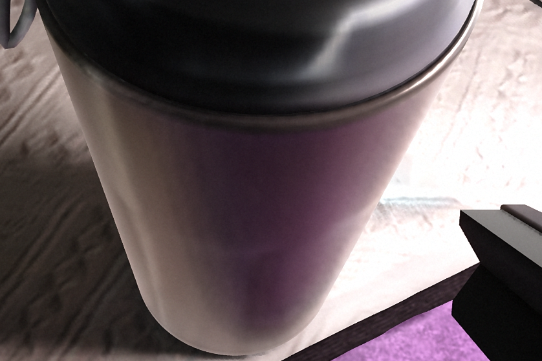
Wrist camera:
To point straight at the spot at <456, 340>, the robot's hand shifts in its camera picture down.
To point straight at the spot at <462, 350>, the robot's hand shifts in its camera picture down.
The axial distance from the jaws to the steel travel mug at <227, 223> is 8 mm.
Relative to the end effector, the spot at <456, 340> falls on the right.
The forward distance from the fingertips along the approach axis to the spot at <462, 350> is 92 mm.
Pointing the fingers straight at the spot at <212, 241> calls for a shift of 1 mm right and 6 mm down.
